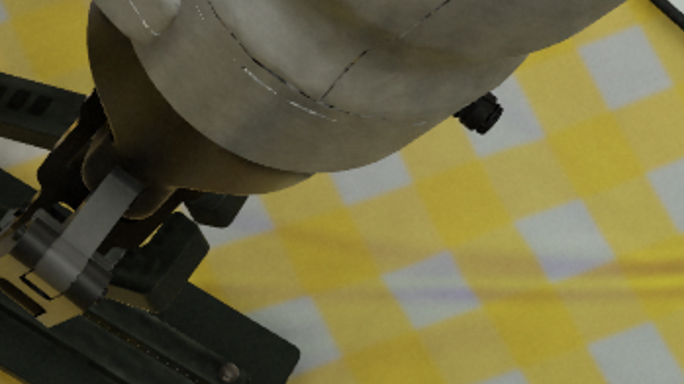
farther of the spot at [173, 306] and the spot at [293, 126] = the spot at [173, 306]
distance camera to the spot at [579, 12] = 43.9 centimetres
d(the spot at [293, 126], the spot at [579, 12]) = 8.9 centimetres
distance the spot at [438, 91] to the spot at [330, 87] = 2.3 centimetres
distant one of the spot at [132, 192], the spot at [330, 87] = the spot at [132, 192]
